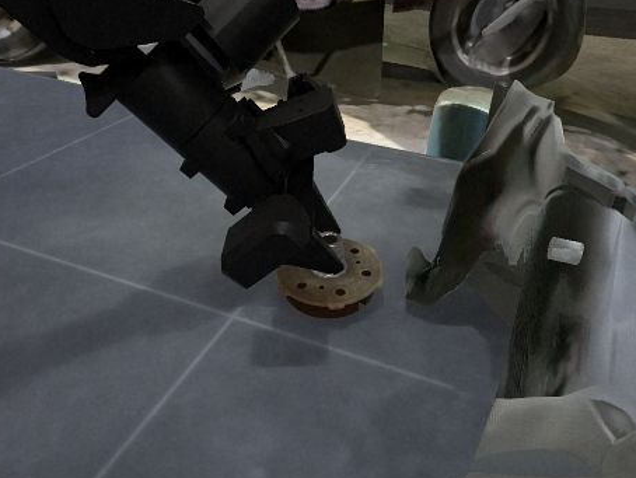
Is the separation between the spot at 562,276 and the camera under 60cm? Answer in JSON.
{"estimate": true}

Tell me how far into the scene the spot at 534,149 sits, measured from the camera. Use centimeters. Answer in JSON.
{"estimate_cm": 30.2}

camera to the spot at 541,3 distance pls
Use centimeters. Answer in JSON.
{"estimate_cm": 106.9}

